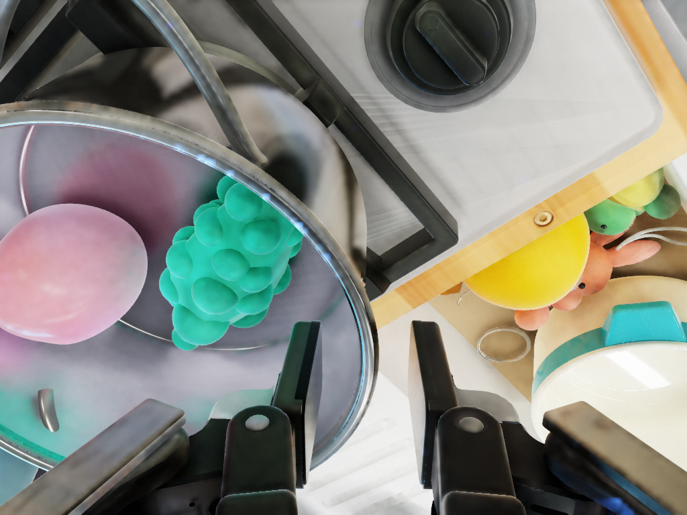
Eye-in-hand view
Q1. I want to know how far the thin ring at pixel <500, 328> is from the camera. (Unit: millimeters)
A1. 382 mm

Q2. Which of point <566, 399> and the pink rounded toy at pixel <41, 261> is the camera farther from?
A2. point <566, 399>

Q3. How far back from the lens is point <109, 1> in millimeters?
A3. 164 mm

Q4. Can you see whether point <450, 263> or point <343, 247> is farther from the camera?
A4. point <450, 263>

